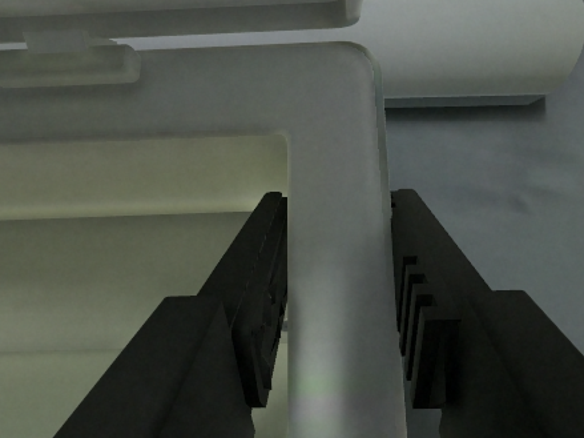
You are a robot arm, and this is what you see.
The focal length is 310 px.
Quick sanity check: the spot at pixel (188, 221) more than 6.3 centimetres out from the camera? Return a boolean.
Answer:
true
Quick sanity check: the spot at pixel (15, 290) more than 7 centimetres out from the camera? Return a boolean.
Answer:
true
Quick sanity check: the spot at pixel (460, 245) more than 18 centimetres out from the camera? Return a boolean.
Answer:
false
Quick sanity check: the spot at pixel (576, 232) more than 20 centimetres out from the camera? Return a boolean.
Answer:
false
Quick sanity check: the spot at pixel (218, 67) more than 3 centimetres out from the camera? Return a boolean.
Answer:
true
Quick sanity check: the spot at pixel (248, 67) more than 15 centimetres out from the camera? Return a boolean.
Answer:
false
